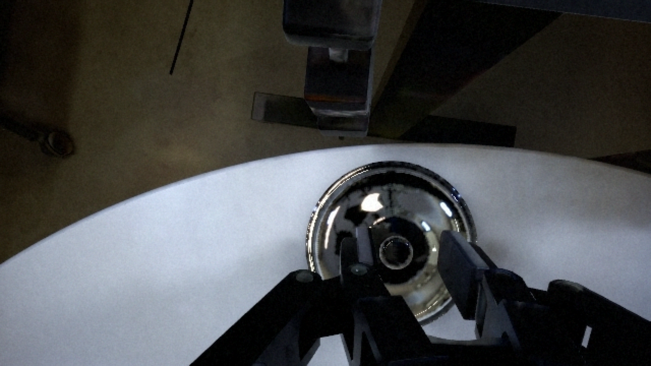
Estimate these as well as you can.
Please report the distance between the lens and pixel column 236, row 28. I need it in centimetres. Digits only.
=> 93
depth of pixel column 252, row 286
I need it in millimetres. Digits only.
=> 198
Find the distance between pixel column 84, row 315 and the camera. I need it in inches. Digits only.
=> 8
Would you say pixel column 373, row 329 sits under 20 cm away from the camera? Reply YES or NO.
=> YES
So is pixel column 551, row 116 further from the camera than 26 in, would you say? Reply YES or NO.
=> YES
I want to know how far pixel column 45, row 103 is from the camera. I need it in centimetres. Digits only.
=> 95
